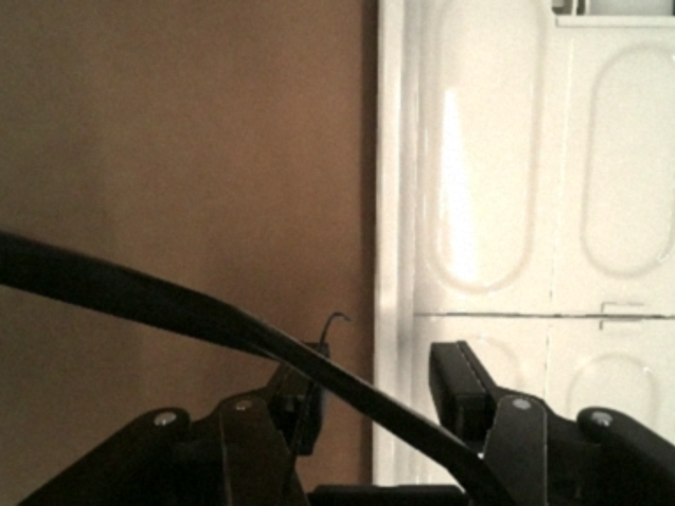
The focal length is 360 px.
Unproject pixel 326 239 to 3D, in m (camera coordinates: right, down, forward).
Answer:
(-0.006, -0.009, 0.242)

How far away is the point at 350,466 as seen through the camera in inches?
10.22

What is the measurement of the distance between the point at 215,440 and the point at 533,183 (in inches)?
7.57

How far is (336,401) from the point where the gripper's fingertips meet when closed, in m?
0.113

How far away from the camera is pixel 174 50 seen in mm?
237

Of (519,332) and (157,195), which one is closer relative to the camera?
(519,332)

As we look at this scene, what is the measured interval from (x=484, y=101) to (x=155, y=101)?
0.659 ft

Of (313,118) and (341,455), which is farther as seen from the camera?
(341,455)

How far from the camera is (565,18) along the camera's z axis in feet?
0.591

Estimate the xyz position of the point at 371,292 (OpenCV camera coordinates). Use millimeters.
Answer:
(24, 27, 243)

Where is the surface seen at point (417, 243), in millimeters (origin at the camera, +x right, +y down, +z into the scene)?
(46, -5, 204)

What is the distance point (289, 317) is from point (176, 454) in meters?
0.159

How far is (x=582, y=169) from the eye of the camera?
0.189 m

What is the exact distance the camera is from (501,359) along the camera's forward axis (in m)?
0.209

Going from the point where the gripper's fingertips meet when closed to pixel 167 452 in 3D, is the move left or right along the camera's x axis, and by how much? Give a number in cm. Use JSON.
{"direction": "left", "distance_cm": 5.8}

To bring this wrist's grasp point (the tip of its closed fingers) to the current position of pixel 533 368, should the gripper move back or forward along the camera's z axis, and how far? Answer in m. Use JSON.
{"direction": "forward", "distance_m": 0.048}

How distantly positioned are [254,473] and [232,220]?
193mm

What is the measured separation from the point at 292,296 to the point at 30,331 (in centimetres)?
18.1

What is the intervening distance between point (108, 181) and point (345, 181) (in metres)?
0.154

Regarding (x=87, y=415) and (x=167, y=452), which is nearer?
(x=167, y=452)

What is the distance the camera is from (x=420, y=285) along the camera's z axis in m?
0.206

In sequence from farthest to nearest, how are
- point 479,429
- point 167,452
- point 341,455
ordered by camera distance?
point 341,455
point 479,429
point 167,452

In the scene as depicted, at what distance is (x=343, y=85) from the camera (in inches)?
9.01

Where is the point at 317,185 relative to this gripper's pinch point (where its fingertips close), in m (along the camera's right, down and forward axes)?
(-0.031, -0.091, 0.080)

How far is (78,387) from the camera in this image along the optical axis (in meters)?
0.271

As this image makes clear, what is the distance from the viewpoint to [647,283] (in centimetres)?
19.3

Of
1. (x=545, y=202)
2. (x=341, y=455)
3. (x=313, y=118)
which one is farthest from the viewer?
(x=341, y=455)
